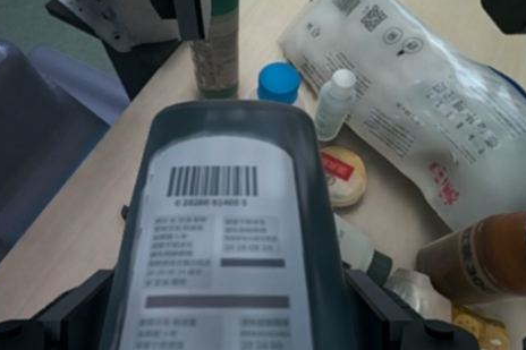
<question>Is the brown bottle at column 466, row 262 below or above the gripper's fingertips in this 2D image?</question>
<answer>above</answer>
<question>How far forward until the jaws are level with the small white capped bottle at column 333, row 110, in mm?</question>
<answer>about 262 millimeters</answer>
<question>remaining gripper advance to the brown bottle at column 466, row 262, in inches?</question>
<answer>about 6.7 inches</answer>
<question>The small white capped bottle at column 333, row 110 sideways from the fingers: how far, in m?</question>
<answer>0.098 meters to the right</answer>
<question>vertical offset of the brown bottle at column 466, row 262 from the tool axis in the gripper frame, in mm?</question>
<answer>38 millimeters down</answer>
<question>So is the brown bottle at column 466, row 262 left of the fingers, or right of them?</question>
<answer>right</answer>
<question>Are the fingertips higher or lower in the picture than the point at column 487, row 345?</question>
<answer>higher</answer>
